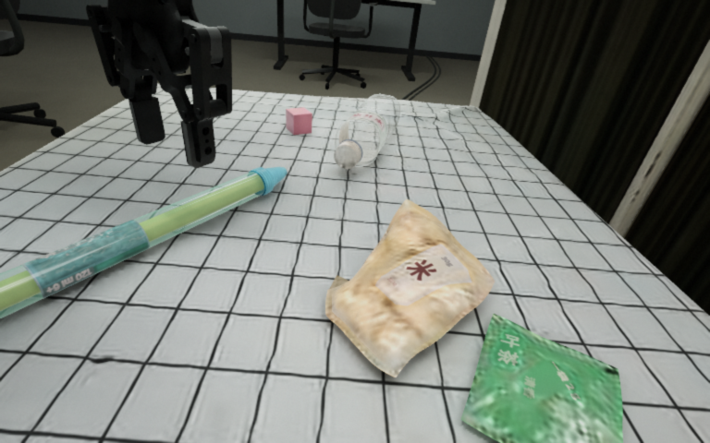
Estimate the camera's range to the green packet at <540, 397>. In meters, please. 0.236m
Is the distance from the camera to the pink cube at <300, 125> greater than the distance to the green tube toy at <186, 214>? yes
The pink cube at <300, 125> and the tan snack bag at <421, 266>: distance, in meters? 0.385m
Find the depth of the spot at pixel <283, 173>. In meters, please. 0.445m
In this picture, how far from the camera is the clear plastic water bottle at <367, 130>, in meters? 0.489m
Between the spot at pixel <662, 219> and the tan snack bag at <421, 266>, which is at greater depth? the spot at pixel <662, 219>
